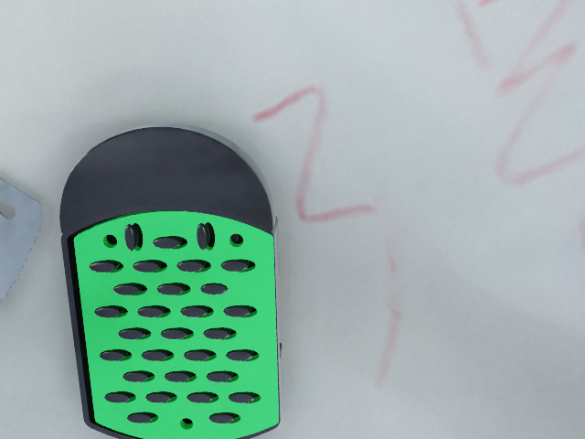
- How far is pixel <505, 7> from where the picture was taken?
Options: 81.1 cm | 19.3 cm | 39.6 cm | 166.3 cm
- 19.3 cm
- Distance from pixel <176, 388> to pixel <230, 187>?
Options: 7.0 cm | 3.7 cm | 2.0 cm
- 7.0 cm
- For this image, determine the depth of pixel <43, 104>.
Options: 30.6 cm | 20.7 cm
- 20.7 cm
